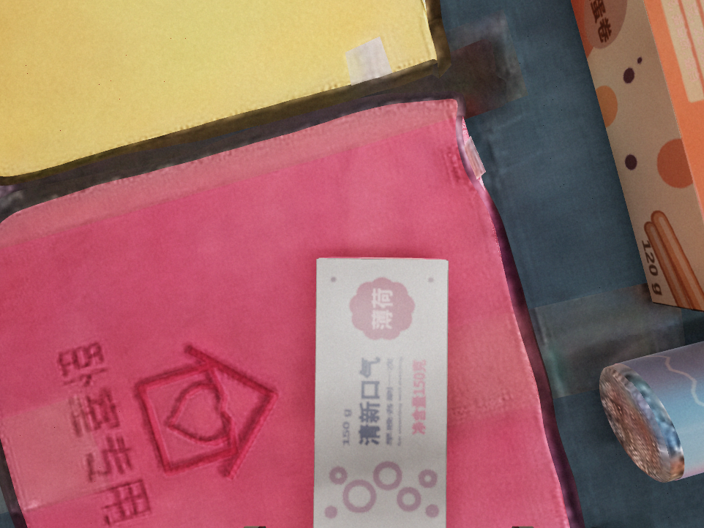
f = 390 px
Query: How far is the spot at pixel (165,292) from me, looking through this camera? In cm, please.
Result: It's 23.1 cm away.
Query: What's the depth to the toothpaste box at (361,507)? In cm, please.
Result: It's about 17.8 cm away.
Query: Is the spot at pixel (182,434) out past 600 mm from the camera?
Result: No
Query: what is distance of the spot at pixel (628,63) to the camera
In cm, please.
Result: Somewhere near 17.2 cm.
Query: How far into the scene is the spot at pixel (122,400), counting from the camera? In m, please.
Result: Its depth is about 0.236 m.
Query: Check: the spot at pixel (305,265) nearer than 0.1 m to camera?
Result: No
